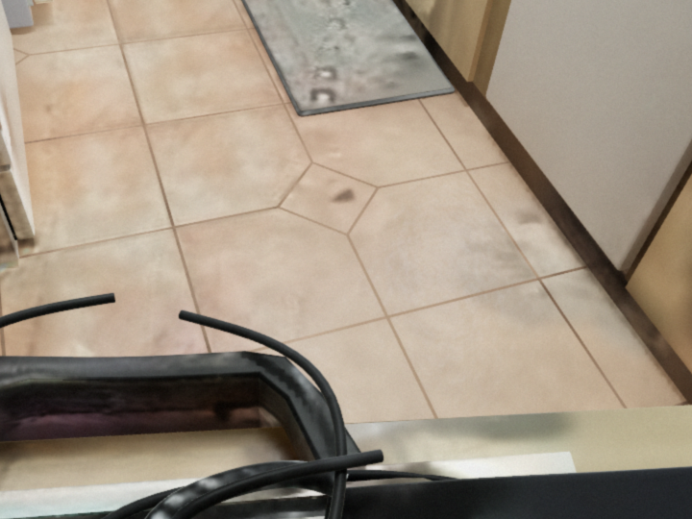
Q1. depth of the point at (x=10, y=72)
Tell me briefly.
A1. Its depth is about 1.70 m.

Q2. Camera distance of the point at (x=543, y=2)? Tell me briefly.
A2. It's 1.52 m away.

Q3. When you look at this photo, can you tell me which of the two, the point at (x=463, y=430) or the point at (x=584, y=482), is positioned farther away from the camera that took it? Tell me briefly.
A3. I'd go with the point at (x=463, y=430).

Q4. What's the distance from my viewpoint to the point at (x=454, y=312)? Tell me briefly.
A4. About 1.52 m.

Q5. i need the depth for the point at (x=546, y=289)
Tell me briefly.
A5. Maybe 1.59 m.

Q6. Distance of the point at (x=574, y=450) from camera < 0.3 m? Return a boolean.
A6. False

